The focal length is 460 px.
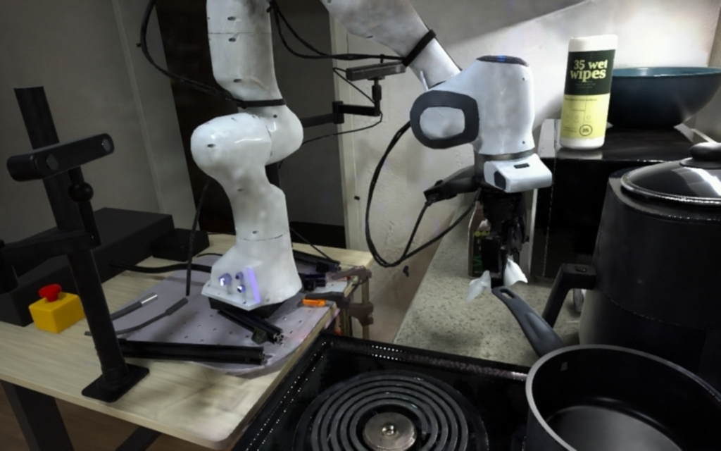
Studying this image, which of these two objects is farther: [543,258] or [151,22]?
[151,22]

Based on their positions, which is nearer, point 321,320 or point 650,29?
point 321,320

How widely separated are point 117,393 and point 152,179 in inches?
53.96

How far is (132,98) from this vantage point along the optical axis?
1847 mm

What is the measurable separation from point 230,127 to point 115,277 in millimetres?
656

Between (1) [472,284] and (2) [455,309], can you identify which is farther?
(2) [455,309]

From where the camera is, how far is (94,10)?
5.770 ft

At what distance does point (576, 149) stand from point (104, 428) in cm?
196.1

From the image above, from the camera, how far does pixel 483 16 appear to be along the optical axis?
1.283 m

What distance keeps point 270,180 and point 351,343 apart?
0.650m

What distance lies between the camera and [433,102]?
658 mm

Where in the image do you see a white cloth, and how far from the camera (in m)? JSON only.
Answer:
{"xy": [473, 289], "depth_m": 0.771}

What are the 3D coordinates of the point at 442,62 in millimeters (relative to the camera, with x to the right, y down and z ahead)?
(136, -270, 754)

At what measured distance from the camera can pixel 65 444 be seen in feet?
4.384

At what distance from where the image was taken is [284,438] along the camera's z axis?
0.565 metres

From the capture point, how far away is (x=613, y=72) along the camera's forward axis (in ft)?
3.936

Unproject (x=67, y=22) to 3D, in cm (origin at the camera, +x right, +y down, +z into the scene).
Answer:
(-117.5, -81.4, 182.7)

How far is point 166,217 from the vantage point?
53.48 inches
